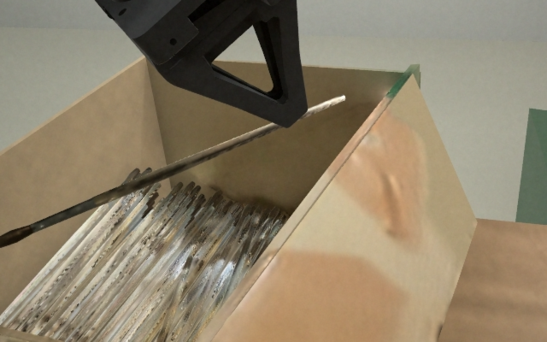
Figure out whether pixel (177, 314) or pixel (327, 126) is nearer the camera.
pixel (177, 314)
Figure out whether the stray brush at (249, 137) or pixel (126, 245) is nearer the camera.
stray brush at (249, 137)
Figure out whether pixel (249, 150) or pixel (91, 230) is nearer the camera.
pixel (91, 230)
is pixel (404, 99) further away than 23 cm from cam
yes
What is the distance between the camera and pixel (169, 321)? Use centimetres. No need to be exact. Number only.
39
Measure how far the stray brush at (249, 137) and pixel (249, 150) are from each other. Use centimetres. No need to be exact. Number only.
20
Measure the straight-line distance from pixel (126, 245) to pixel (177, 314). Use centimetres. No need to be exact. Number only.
7
